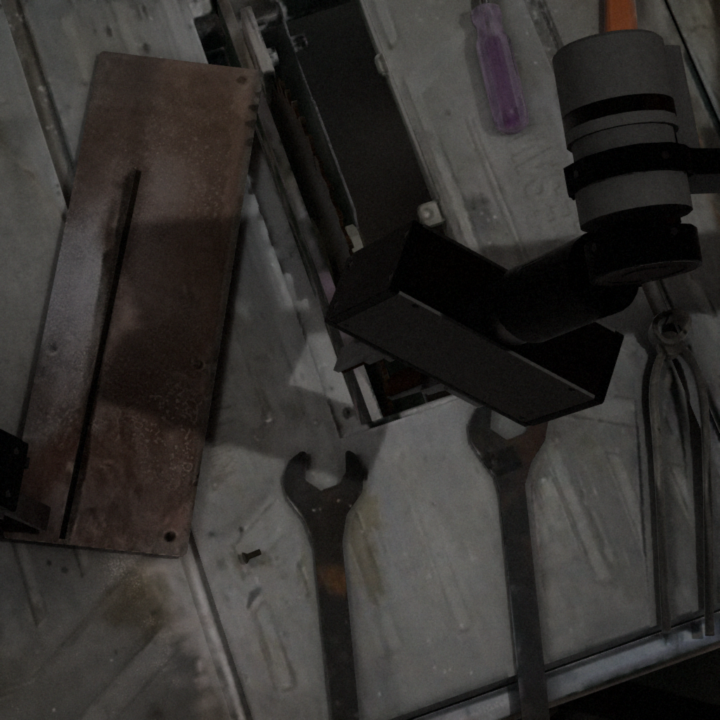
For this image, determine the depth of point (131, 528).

4.3 ft

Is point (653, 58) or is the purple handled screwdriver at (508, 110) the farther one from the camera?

The purple handled screwdriver at (508, 110)

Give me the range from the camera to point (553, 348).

3.6 ft

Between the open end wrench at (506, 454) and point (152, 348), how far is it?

0.8 ft

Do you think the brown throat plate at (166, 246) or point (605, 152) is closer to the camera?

Point (605, 152)

